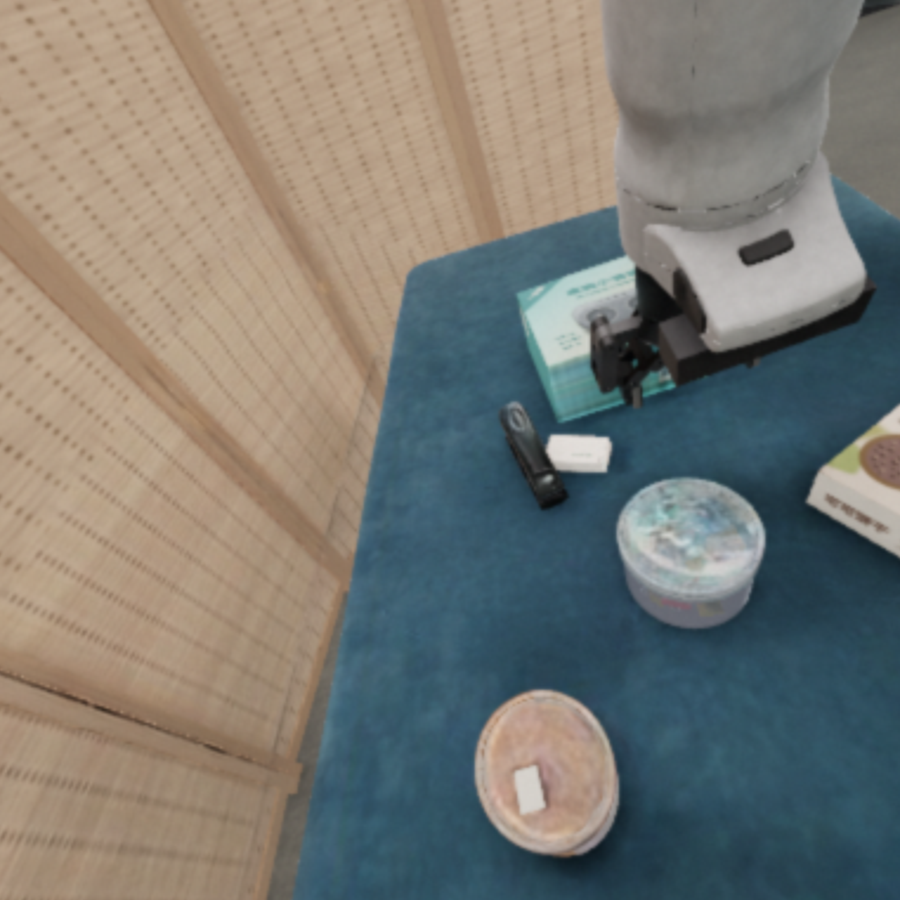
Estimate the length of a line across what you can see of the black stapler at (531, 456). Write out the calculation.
Actual span ≈ 12.1 cm
Endpoints: (506, 404), (556, 505)
Span in pixels = √((556 - 506)² + (505 - 404)²) = 113 px
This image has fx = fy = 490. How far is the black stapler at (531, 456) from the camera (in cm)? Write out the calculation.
Distance from the camera = focal length · actual span / span in pixels = 490 · 12.1 / 113 = 52.5 cm
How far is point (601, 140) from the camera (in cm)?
118.3
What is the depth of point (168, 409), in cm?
89.1
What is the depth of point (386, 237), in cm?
120.2
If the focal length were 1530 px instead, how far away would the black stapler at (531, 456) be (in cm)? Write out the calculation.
Distance from the camera = focal length · actual span / span in pixels = 1530 · 12.1 / 113 = 163.8 cm
